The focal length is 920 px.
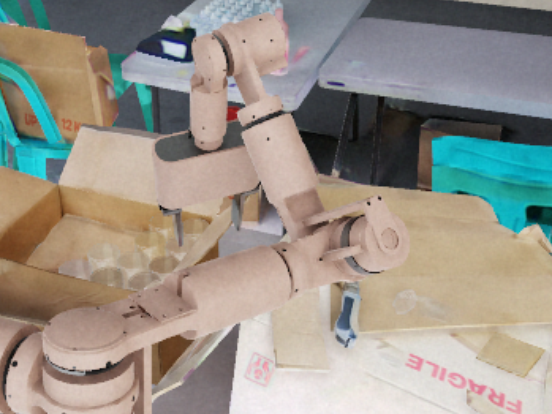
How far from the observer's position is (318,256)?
1.05 metres

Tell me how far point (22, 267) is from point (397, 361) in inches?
27.16

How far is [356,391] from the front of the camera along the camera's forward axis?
1.35 meters

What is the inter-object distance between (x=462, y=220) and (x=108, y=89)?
1.73m

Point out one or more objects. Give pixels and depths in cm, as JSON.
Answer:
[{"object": "grey blue box cutter", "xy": [351, 302], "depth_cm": 143.7}]

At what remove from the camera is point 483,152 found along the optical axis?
220.6cm

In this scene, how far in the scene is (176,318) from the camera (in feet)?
2.98

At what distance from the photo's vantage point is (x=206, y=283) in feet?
3.06

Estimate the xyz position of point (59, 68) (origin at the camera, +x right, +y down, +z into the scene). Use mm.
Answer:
(-693, -443, 2917)

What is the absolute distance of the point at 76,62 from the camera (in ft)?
9.49

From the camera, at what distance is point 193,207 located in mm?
1784

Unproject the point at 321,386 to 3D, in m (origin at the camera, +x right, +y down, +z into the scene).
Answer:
(0.068, 0.266, 1.360)

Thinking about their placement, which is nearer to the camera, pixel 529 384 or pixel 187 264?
pixel 529 384

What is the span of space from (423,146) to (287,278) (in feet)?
6.95

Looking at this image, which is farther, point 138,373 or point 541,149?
point 541,149

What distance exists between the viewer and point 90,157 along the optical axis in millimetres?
1869

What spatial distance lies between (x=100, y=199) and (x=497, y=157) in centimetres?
95.8

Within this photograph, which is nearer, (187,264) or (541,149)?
(187,264)
